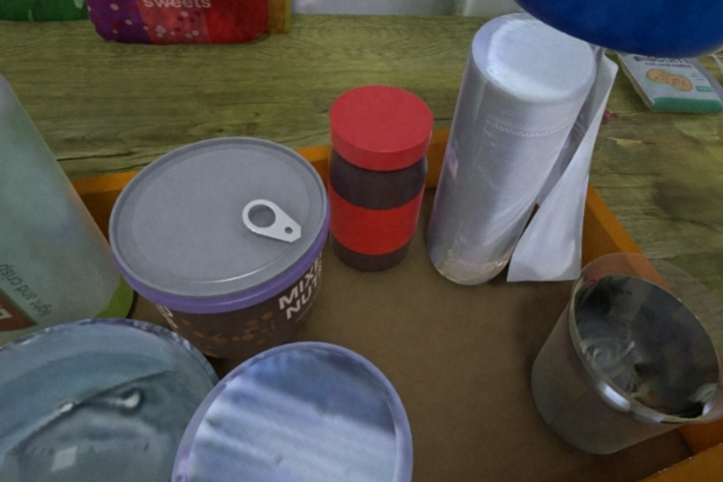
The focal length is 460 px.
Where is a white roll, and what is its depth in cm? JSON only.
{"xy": [518, 122], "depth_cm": 20.6}
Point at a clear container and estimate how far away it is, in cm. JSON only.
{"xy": [666, 338], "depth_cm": 23.6}
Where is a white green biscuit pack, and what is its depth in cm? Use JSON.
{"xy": [691, 80], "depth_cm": 47.8}
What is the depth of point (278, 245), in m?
0.220
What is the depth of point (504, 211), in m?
0.251
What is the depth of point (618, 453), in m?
0.249
